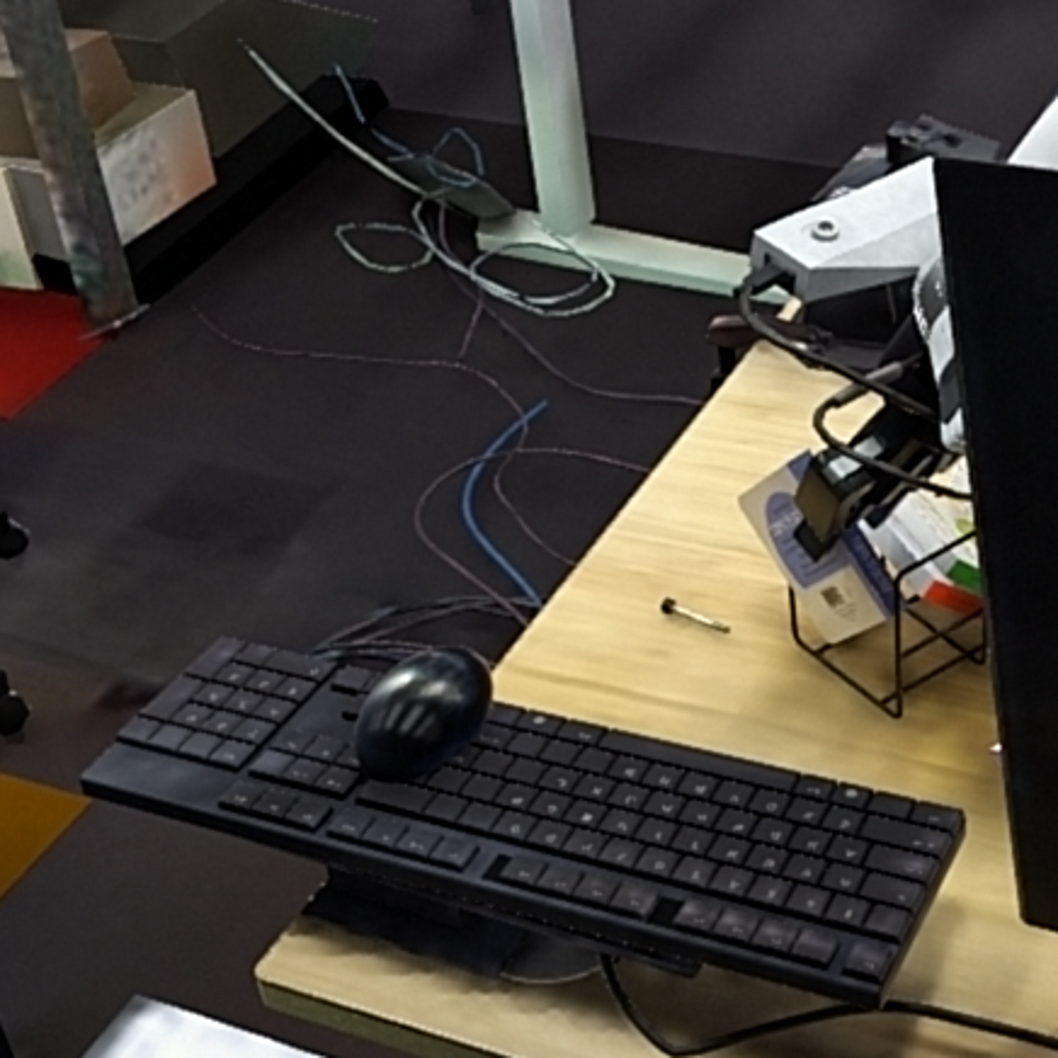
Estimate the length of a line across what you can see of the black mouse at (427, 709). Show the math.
Real size ≈ 8.6 cm
Opposite edges: (364, 773), (480, 657)
Apparent size = √((480 − 364)² + (773 − 657)²) = 164 px
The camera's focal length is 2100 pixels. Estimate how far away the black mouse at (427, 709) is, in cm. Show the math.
Distance from the camera = focal length × real size / apparent size = 2100 × 8.6 / 164 = 110.1 cm
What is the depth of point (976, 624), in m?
1.228
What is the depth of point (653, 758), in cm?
104.7
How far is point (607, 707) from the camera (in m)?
1.189
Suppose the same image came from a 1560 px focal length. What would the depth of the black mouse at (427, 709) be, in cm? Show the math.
Distance from the camera = focal length × real size / apparent size = 1560 × 8.6 / 164 = 81.8 cm
